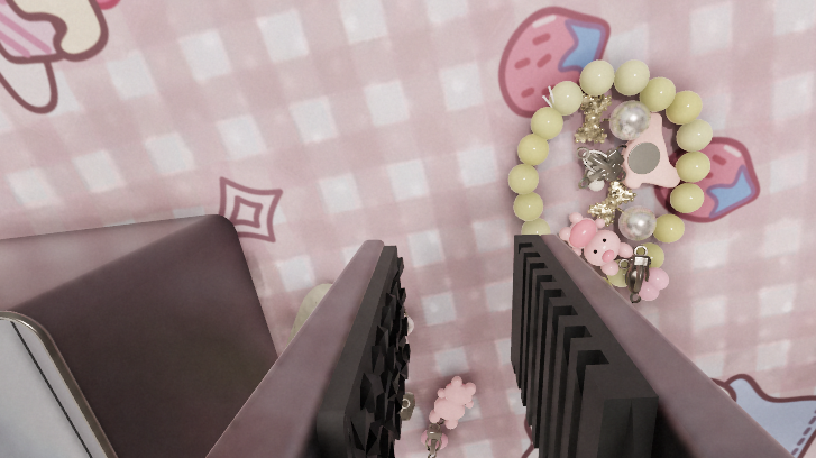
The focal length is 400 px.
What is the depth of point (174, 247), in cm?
11.0
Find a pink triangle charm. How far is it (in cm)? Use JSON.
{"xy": [645, 148], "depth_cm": 12.4}
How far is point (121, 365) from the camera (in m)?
0.088
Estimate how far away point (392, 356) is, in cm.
4.9
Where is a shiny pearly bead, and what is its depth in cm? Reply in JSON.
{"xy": [630, 113], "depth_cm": 11.5}
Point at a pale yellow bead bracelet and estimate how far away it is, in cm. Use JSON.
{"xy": [601, 81], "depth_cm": 11.3}
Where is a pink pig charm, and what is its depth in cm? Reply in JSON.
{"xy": [605, 248], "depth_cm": 12.8}
